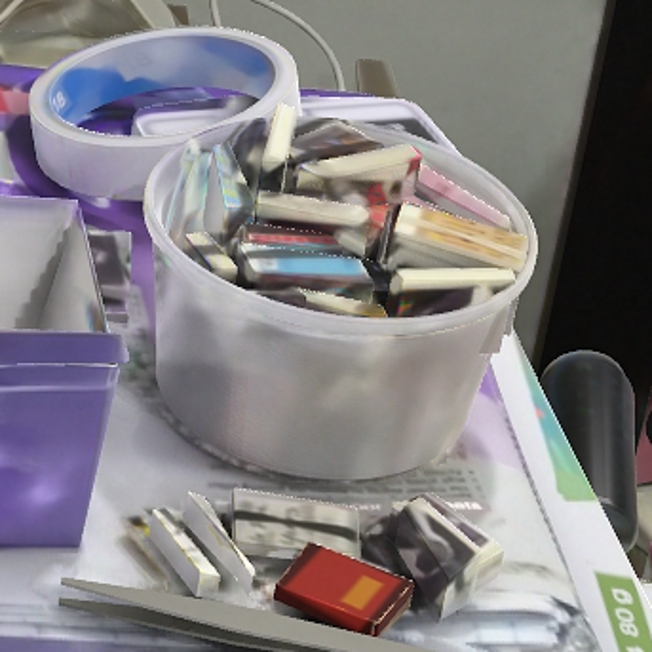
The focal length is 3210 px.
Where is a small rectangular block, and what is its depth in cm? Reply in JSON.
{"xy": [443, 552], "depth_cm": 88.1}
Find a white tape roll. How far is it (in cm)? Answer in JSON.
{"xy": [86, 76], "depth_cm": 107.9}
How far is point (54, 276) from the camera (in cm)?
93.9
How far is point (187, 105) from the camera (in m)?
1.072
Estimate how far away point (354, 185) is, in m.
0.937
